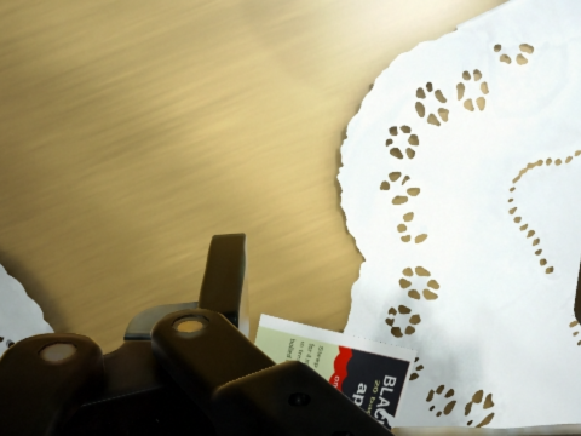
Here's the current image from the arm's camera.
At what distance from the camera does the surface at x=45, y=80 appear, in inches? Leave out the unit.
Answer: 10
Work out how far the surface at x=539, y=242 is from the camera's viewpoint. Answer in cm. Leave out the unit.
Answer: 27
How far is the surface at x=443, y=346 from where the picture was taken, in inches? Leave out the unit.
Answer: 11
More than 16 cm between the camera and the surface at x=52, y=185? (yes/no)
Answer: Yes
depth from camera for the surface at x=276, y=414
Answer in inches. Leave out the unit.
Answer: 3
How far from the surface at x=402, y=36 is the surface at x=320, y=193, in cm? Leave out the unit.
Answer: 6
